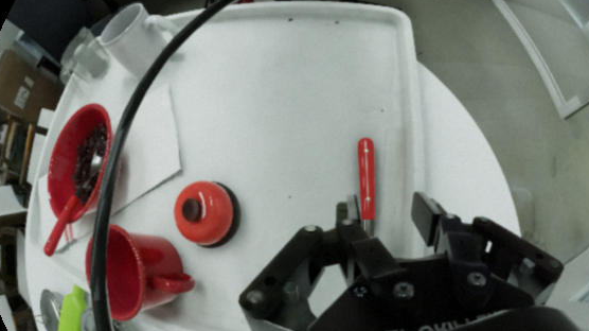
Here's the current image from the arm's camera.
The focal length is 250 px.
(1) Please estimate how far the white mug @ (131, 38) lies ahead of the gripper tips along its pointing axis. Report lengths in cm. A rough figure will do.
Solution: about 11cm
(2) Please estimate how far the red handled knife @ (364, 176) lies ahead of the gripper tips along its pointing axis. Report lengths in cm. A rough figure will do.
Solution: about 8cm
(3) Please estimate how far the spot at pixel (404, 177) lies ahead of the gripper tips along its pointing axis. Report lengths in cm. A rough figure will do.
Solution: about 8cm
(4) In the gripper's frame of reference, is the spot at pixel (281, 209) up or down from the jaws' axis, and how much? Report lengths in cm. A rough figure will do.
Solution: down: 4cm
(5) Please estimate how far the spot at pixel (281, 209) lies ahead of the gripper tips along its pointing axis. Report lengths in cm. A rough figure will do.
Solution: about 7cm
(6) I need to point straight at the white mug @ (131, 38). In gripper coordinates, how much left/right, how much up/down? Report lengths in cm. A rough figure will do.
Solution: left: 30cm; up: 18cm
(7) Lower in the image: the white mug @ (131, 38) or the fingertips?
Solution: the fingertips
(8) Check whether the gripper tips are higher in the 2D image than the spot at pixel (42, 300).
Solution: yes
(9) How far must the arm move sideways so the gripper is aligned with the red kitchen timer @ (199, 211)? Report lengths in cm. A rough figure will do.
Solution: left: 16cm
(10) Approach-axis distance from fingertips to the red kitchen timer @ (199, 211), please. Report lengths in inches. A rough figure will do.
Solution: about 1in
